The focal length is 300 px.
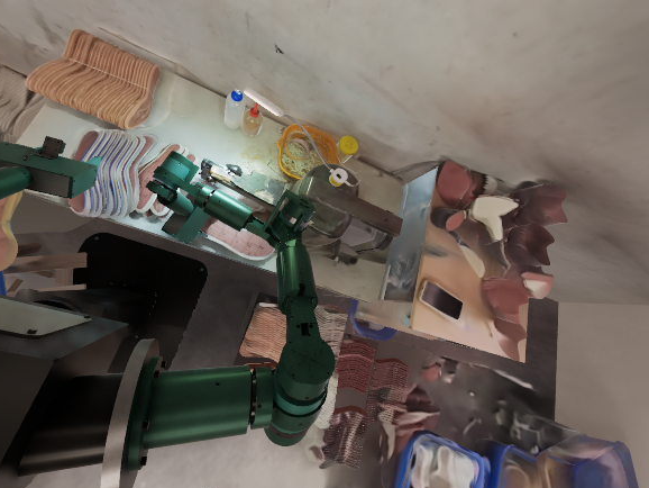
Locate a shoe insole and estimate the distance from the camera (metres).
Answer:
[80,155], 0.871 metres

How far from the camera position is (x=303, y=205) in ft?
2.146

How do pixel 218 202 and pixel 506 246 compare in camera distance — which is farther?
pixel 506 246

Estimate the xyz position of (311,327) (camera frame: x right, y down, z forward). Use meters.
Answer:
(-0.016, 0.122, 0.468)

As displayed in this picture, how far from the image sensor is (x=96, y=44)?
89.3 centimetres

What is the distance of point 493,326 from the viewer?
1.073 metres

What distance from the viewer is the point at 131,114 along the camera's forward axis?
88.6 centimetres

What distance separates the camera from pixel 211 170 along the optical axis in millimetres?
835

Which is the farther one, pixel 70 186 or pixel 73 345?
pixel 70 186

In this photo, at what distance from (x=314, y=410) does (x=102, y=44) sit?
3.766 ft

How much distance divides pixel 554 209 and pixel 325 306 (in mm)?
1116

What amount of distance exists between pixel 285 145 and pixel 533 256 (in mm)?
948

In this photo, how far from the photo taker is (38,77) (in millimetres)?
829

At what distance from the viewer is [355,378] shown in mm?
1647

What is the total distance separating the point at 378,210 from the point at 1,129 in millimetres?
1566

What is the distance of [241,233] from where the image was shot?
969 mm

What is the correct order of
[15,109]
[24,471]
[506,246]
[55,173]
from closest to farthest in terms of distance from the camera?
1. [24,471]
2. [55,173]
3. [506,246]
4. [15,109]

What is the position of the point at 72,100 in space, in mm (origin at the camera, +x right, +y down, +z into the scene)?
(-691, -401, 850)
